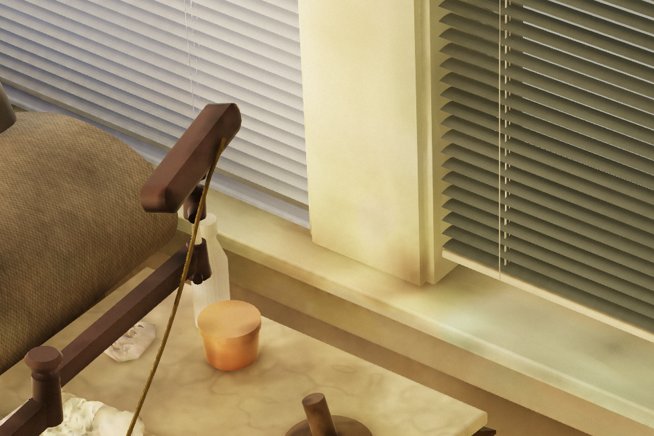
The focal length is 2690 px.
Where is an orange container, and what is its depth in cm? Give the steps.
Pixel: (238, 328)
Edges: (229, 300), (229, 370)
Size in the image = 370 − 300 = 70 px
True size ≈ 8.2 cm
Depth = focal length × true size ÷ size in the image = 2690 × 8.2 ÷ 70 = 315.1 cm
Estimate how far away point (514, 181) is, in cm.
307.0
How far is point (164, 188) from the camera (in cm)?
243.9
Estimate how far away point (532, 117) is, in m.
3.000
